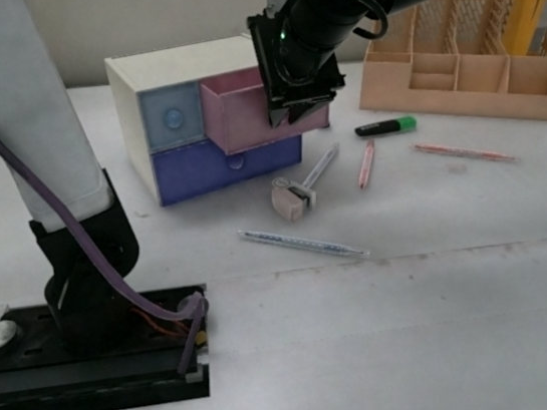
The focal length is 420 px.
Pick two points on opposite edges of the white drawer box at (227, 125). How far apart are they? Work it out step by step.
Physical size ≈ 23.0 cm
Endpoints: (206, 40), (241, 182)
Size in pixels = √((241 − 206)² + (182 − 40)²) = 146 px
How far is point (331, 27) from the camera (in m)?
0.332
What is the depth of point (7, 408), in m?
0.376
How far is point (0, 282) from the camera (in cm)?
47.1
